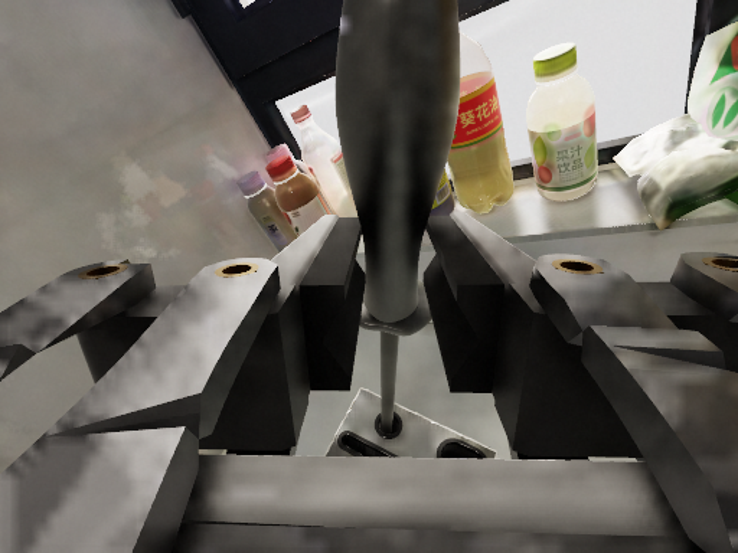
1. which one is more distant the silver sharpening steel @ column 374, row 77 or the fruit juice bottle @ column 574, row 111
fruit juice bottle
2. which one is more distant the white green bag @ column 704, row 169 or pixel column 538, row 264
white green bag @ column 704, row 169
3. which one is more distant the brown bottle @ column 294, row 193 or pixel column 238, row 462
brown bottle @ column 294, row 193
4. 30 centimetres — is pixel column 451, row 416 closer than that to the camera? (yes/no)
no
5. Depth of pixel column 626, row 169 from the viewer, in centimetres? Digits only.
42.4
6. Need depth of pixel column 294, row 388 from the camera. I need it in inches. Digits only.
2.2
